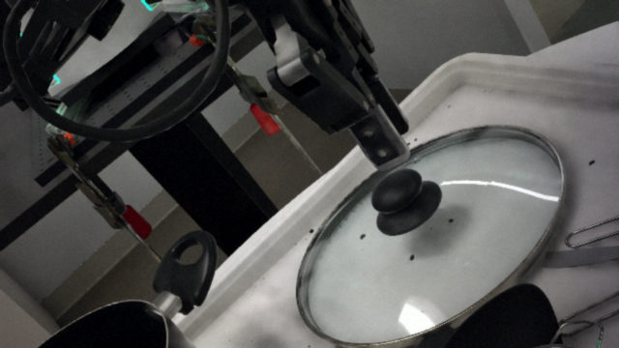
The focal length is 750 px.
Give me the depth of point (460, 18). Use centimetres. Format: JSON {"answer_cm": 212.4}
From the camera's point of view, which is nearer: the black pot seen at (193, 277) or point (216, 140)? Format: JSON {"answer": "black pot seen at (193, 277)"}
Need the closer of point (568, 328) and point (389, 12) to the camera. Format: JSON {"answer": "point (568, 328)"}
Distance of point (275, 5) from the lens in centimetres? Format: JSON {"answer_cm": 35.9}
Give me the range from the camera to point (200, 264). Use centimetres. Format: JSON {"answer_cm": 57.6}
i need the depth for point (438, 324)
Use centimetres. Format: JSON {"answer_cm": 51.5}
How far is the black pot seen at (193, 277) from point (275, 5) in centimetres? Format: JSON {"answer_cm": 27.8}
